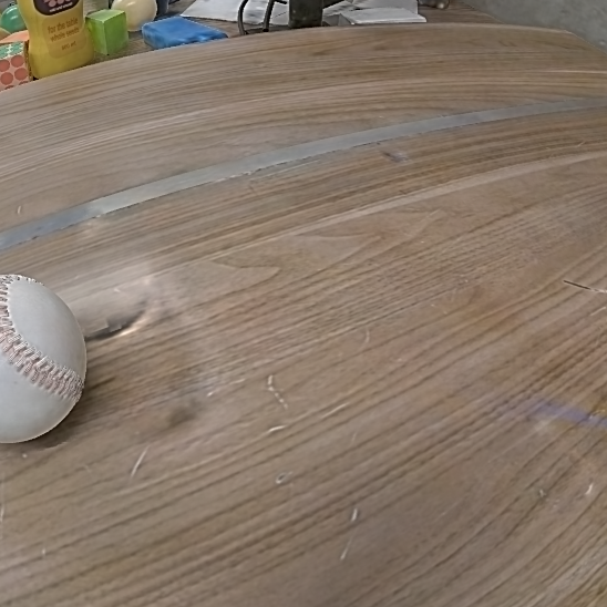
What distance is the white ball at (10, 357) from the camera at?
[1] 16 centimeters [2] 53 centimeters [3] 36 centimeters [4] 24 centimeters
1

The spot at (51, 541) or the yellow mustard bottle at (67, 49), farther from camera?
[1] the yellow mustard bottle at (67, 49) [2] the spot at (51, 541)
1

Distance between the white ball at (10, 357) and the yellow mustard bottle at (67, 49) please
[1] 29 centimeters [2] 15 centimeters [3] 113 centimeters [4] 57 centimeters
4

Taking the spot at (121, 580) as the closer one, how much farther is the spot at (155, 470)?
[1] 3 centimeters [2] 2 centimeters [3] 7 centimeters
1

In this picture, how far from the camera is the spot at (135, 422)?
[1] 22 centimeters [2] 37 centimeters
1

